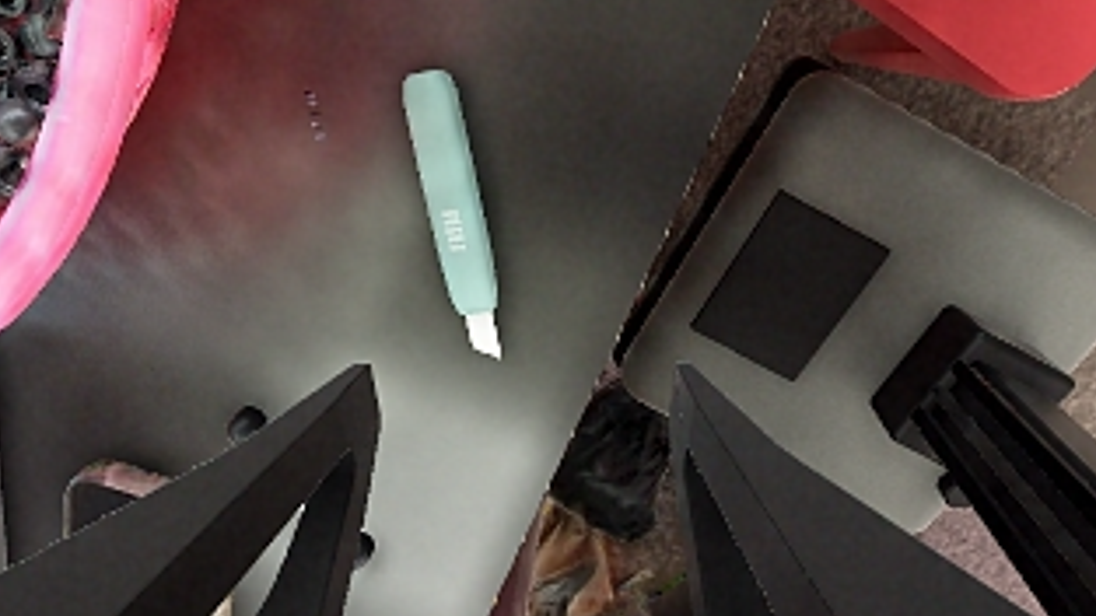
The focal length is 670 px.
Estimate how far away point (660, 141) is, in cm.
22.2
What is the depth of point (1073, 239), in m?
0.74
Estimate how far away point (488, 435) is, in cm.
26.7
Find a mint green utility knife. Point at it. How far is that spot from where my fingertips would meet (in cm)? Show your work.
Where the fingertips would meet: at (522, 394), depth: about 11.9 cm
Mint green utility knife: at (467, 236), depth: about 22.7 cm
Forward = object depth - fingertip depth = 22.7 - 11.9 = 10.8 cm
Right of the fingertips: about -2.6 cm
Down from the fingertips: about -3.2 cm
Distance = sqrt(forward^2 + right^2 + down^2) = sqrt(10.8^2 + (-2.6)^2 + (-3.2)^2) = 11.6 cm
